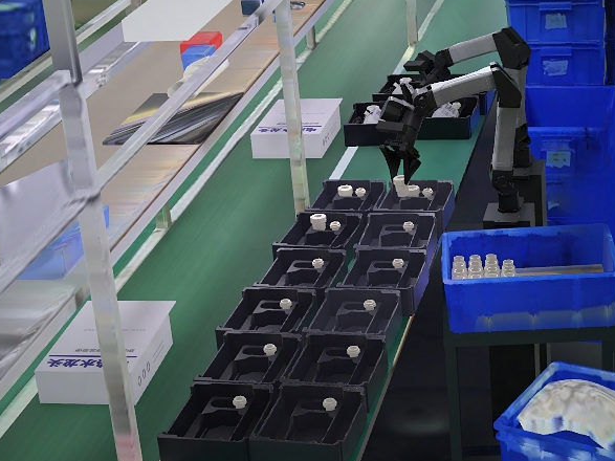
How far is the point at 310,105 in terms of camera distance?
5.200 metres

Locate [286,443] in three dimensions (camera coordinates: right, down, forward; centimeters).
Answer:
(-4.4, 45.3, 306.3)

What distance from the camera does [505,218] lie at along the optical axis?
4.278m

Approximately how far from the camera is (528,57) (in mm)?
4547

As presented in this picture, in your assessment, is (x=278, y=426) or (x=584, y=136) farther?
(x=584, y=136)

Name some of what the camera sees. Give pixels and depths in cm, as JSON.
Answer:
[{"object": "blue fitting bin", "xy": [541, 306], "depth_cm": 391.9}, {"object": "black plastic tray", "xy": [376, 236], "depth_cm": 422.7}]

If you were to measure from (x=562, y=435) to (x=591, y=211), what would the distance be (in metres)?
1.627

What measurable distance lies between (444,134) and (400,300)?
1405 millimetres

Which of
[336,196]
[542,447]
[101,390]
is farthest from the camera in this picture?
[336,196]

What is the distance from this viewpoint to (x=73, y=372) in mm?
3439

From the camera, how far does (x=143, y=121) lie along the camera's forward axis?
360.7 cm

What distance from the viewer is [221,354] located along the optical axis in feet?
11.562

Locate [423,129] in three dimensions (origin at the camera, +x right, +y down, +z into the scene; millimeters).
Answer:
(402, -350, 4988)

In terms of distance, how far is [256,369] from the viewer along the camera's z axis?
11.563 ft

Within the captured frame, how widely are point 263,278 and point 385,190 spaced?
26.87 inches

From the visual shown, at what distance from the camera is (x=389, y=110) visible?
165.34 inches

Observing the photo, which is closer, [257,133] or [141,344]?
[141,344]

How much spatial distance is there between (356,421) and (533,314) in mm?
931
